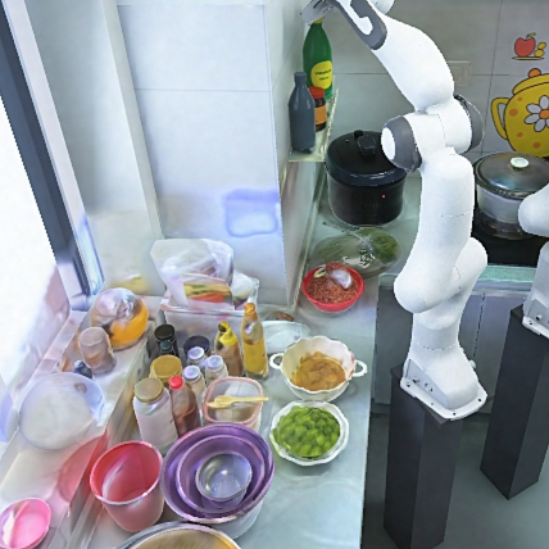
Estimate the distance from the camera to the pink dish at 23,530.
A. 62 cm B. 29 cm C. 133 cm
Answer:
C
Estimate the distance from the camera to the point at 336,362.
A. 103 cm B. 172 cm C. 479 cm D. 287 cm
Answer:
B
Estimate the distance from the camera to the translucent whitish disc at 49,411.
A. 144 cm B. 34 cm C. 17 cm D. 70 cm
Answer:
A
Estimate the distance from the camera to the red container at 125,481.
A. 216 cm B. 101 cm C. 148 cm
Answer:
C
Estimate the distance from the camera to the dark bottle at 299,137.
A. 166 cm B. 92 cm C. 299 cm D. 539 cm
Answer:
A
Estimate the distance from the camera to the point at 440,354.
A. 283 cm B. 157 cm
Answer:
B
